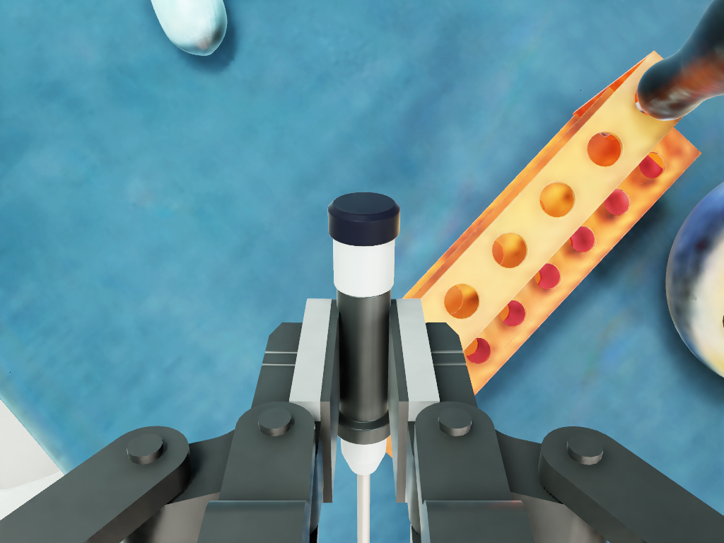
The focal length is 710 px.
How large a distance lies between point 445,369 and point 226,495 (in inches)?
1.95

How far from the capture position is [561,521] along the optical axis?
0.102m

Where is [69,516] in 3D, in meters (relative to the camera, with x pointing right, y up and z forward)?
(-0.038, -0.032, 0.092)

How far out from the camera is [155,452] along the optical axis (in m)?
0.101

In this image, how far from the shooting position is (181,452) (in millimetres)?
103

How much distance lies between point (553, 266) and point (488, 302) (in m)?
0.078

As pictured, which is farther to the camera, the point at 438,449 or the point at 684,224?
the point at 684,224

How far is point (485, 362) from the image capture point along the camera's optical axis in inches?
11.16

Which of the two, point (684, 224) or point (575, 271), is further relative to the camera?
point (684, 224)

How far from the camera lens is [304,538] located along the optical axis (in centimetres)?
8.7

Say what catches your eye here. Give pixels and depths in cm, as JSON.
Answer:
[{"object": "orange rack", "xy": [477, 280], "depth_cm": 25.1}]

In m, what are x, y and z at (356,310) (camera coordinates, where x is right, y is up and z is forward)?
(-0.001, -0.007, 0.138)

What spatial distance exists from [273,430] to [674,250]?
25.0 centimetres

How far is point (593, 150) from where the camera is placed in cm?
29.3

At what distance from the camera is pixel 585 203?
251 millimetres

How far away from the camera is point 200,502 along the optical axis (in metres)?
0.103

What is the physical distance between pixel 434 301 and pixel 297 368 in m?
0.133

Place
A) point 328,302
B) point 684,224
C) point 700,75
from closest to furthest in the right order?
point 328,302 < point 700,75 < point 684,224
